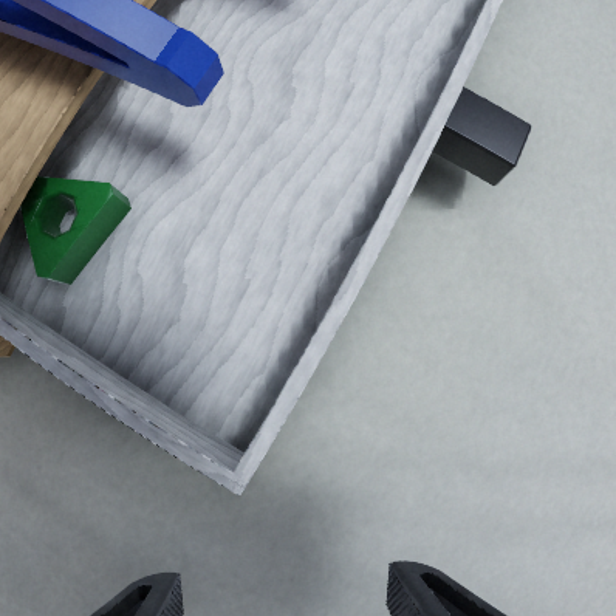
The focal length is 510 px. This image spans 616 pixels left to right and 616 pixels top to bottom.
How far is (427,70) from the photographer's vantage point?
13.6 cm

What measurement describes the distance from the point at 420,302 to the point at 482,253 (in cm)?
2.5

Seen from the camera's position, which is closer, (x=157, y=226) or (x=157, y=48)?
(x=157, y=48)

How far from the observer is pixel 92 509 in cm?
14.1

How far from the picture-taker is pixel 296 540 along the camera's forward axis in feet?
0.46

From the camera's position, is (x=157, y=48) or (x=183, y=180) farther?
(x=183, y=180)

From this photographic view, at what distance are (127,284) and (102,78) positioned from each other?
0.218 ft

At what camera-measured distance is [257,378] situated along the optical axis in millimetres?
129

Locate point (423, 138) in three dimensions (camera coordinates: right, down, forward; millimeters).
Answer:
(27, -39, 112)

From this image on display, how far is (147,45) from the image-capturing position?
0.08 meters

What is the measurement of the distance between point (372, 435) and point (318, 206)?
0.07 metres

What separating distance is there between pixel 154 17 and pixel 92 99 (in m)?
0.07

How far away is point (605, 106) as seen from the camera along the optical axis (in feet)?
0.49

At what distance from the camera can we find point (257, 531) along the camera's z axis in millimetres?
140

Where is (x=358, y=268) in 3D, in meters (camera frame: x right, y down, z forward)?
(0.011, -0.008, 0.109)

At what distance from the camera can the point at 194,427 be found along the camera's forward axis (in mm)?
123
